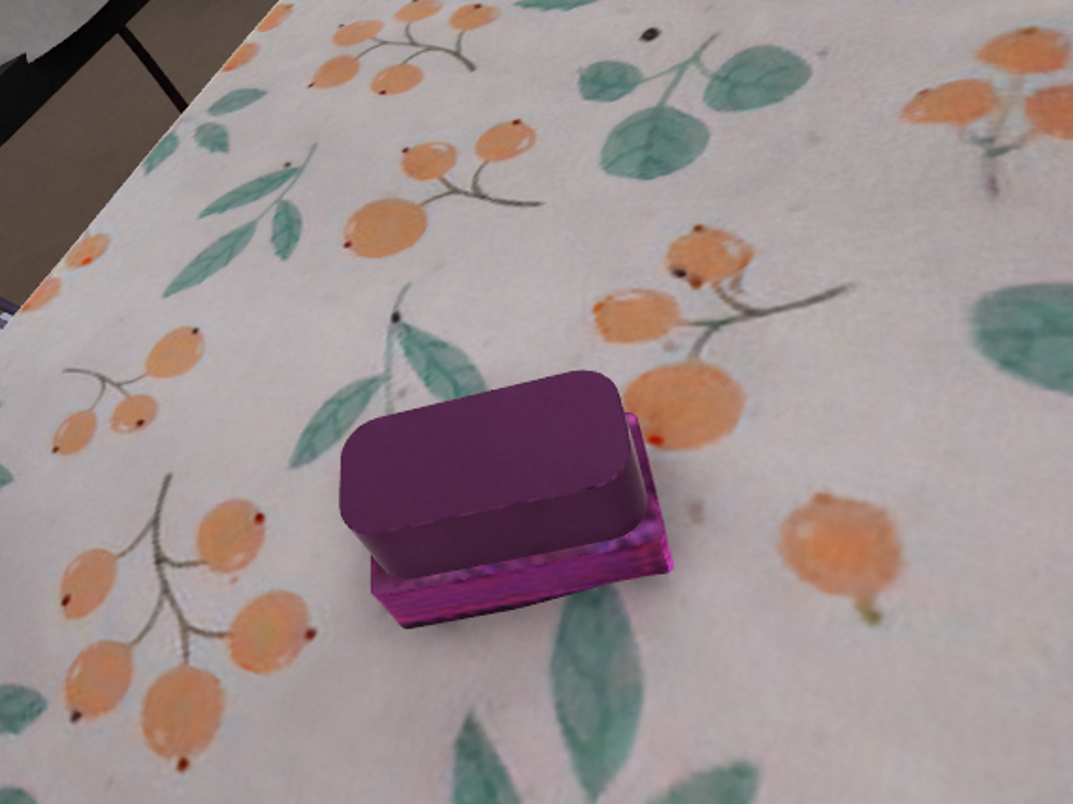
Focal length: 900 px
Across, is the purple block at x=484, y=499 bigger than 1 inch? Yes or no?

yes

